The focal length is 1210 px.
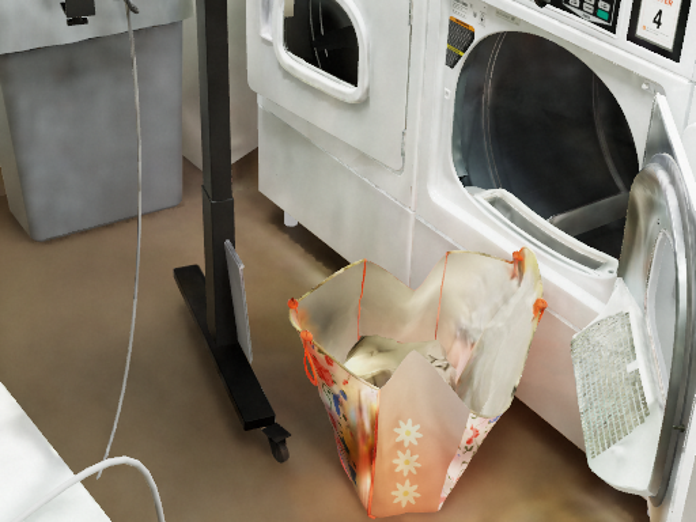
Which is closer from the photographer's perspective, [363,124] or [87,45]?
[363,124]

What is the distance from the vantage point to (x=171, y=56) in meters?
3.15

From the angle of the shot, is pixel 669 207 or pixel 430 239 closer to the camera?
pixel 669 207

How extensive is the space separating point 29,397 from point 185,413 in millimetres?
353

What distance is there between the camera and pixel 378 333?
2.68 meters

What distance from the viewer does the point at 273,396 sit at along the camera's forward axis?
2.67m

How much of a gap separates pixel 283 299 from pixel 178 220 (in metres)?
0.49

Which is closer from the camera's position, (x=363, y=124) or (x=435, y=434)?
(x=435, y=434)

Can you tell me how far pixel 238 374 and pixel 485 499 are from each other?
1.922 feet

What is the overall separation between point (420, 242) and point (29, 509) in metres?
1.73

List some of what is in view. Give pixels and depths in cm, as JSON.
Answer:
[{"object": "bag", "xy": [401, 428], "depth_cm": 233.5}]

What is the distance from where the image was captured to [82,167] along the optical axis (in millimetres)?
3162

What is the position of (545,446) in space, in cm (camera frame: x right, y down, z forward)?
(41.8, 39.2, 254.7)

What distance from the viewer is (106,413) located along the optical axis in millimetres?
2613

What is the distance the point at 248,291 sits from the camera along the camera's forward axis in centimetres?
303.3

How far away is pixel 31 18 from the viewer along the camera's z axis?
2867mm

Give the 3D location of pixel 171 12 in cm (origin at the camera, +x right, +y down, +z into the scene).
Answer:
(-44.6, -62.9, 305.9)

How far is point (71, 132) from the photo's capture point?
3095 millimetres
